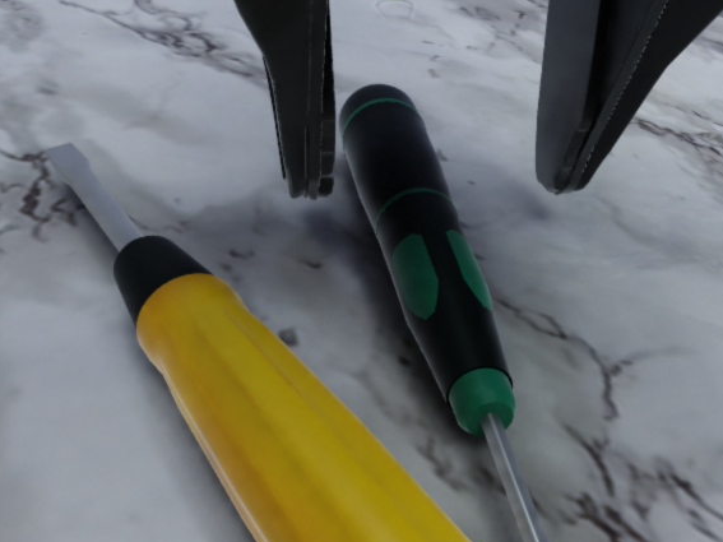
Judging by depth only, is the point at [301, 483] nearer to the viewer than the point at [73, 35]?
yep

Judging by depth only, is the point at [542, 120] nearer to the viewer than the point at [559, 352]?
nope

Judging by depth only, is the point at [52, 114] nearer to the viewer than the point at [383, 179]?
nope

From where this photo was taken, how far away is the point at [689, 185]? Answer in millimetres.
~219 mm

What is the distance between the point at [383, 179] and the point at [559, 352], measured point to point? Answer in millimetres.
~49 mm

